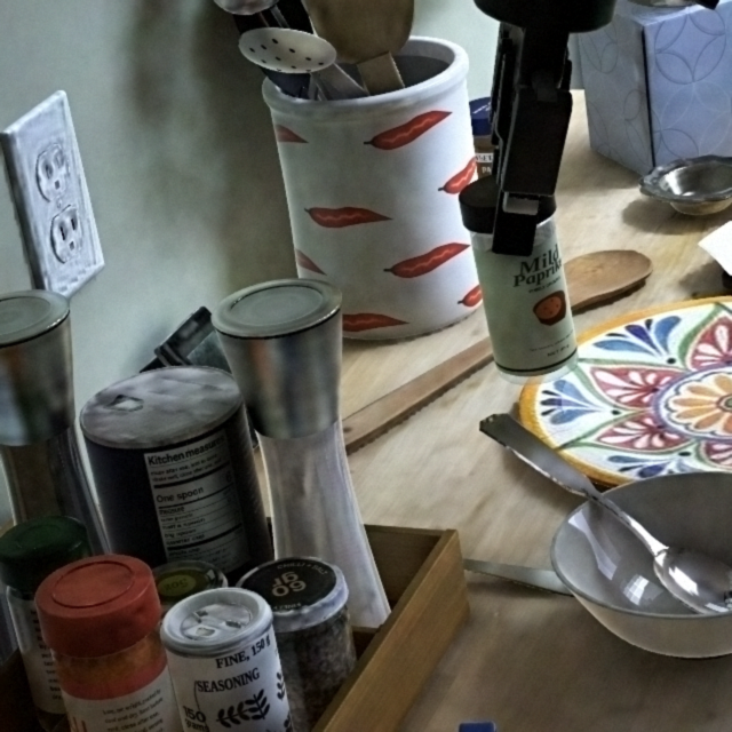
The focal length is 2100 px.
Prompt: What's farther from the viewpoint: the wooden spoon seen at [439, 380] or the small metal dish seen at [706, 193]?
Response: The small metal dish

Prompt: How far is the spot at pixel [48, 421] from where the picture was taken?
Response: 1.07 m

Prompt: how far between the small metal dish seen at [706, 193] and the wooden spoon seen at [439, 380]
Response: 0.35 m

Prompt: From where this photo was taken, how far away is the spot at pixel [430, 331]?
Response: 1.46 m

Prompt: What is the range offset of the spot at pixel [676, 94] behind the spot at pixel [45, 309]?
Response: 0.55 m

